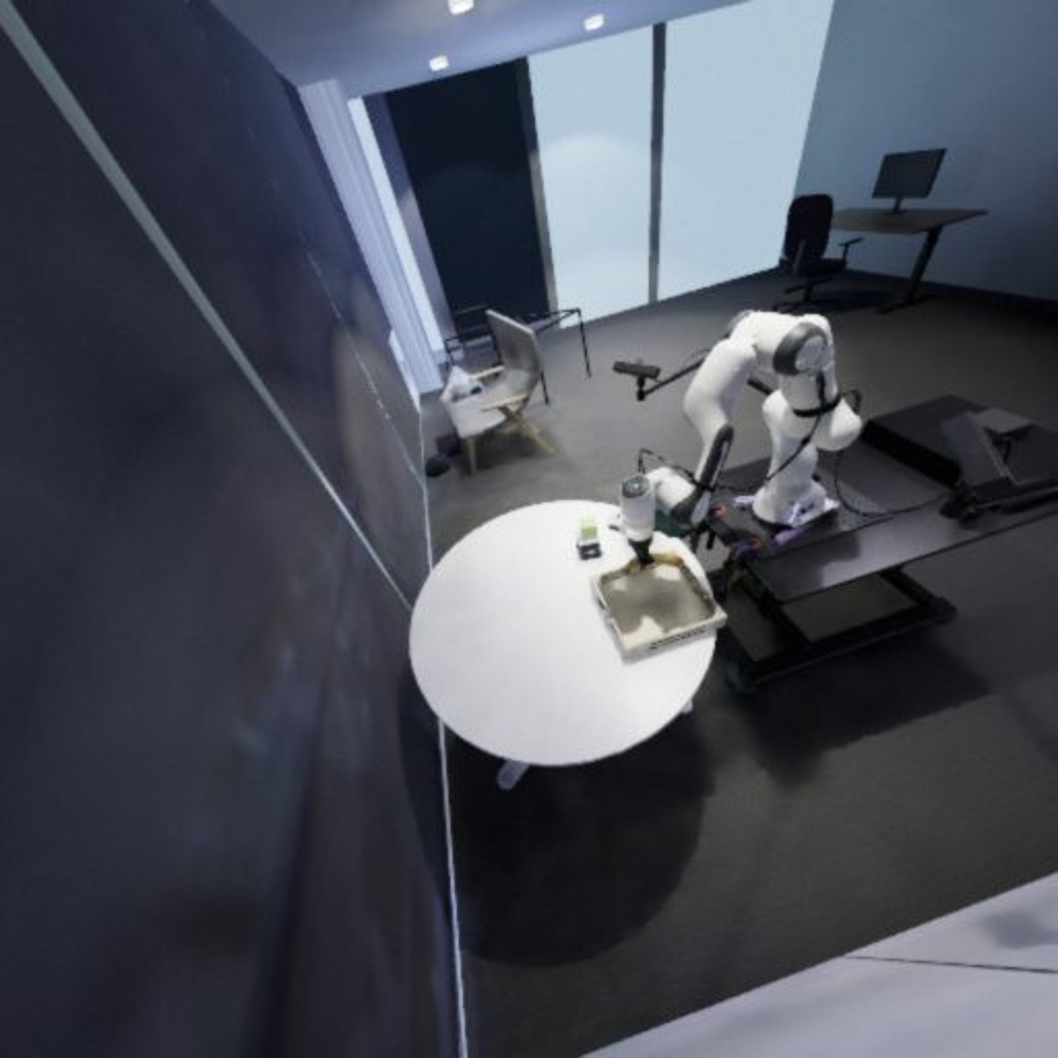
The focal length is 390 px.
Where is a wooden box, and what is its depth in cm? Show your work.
Location: (674, 606)
Edges: (607, 618), (702, 586)
Apparent span = sqrt((702 - 607)**2 + (618 - 586)**2) = 100 px
Physical span ~ 31.3 cm
Depth = focal length * physical span / apparent span = 390 * 31.3 / 100 = 122.1 cm
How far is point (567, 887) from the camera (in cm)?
132.1
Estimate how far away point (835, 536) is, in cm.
121.5
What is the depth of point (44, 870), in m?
0.406
